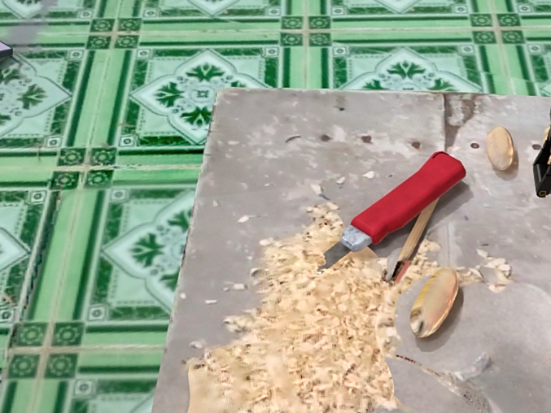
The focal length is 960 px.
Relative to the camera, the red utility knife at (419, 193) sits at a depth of 918 mm.
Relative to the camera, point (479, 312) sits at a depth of 848 mm.
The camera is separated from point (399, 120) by 1030 mm.
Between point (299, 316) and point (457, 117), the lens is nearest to point (299, 316).
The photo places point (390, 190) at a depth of 958 mm.
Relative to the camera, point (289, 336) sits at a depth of 827 mm.
